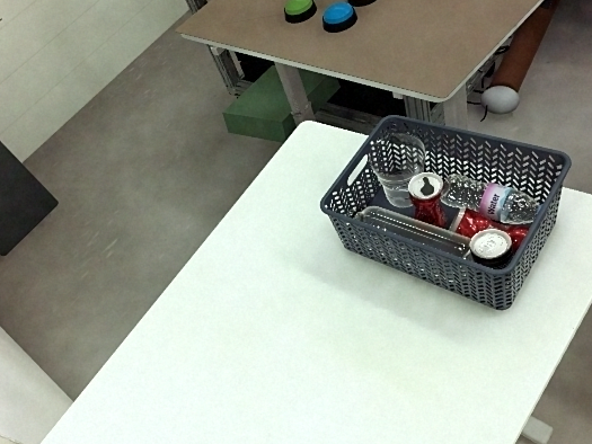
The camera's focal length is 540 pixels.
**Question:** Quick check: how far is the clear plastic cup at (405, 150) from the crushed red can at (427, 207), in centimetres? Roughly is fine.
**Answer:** 13

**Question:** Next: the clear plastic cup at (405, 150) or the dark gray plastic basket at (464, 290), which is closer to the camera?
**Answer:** dark gray plastic basket

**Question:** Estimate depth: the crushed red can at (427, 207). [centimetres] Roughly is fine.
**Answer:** 84

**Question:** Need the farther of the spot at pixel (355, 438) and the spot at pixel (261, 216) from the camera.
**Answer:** spot at pixel (261, 216)

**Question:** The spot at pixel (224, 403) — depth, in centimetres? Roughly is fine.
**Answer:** 82

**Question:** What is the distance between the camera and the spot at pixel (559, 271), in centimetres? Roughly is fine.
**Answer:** 81

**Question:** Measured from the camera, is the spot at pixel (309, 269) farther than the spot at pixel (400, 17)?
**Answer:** No.

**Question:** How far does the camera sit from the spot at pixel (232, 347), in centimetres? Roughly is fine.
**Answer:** 88

